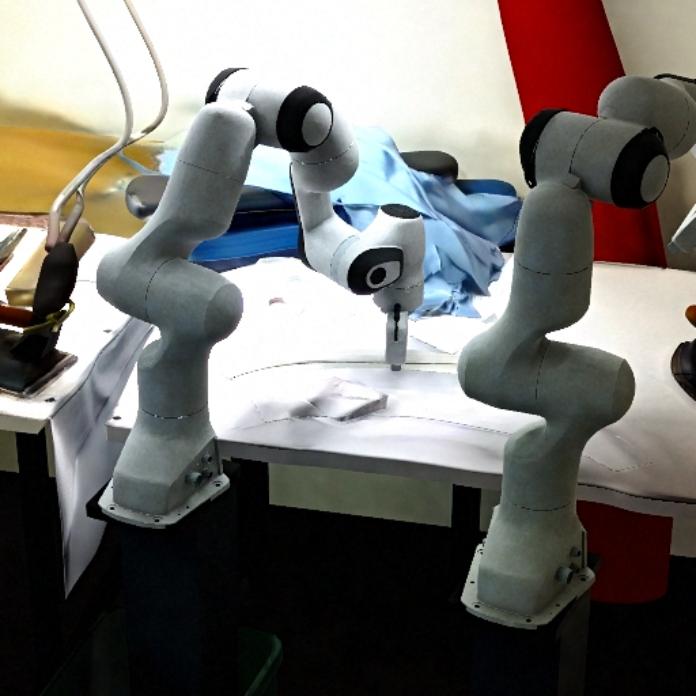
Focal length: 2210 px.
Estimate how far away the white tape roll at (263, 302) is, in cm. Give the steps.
Physical size ≈ 9.0 cm
Edge pixels: (254, 305), (304, 305)
Size in the image = 304 - 254 = 50 px
Depth = focal length · physical size / size in the image = 2210 · 9.0 / 50 = 397.8 cm
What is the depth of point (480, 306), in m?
4.05
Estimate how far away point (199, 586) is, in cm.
355.1
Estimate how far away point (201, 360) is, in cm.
339.2
